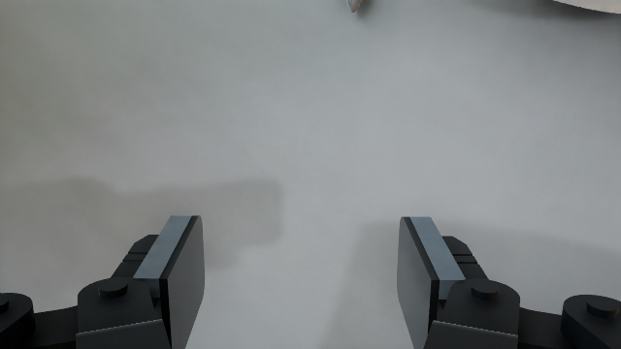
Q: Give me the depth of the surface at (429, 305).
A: 4.7 in.
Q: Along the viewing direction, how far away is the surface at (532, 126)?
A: 7.7 in.
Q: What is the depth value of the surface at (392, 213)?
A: 8.0 in.
